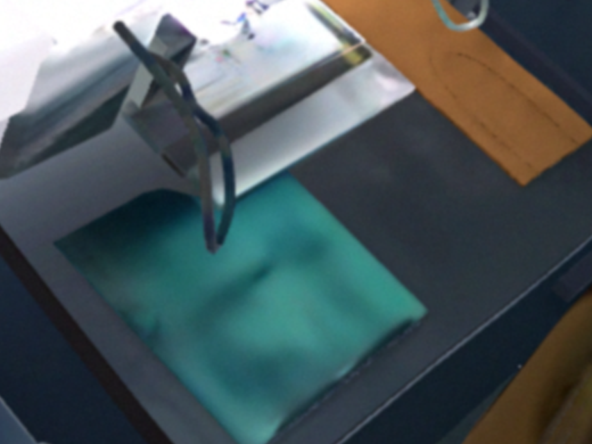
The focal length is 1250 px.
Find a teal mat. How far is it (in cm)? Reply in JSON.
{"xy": [202, 323], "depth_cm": 155.0}
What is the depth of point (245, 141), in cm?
177.1
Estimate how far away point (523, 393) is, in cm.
204.4
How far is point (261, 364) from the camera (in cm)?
153.6
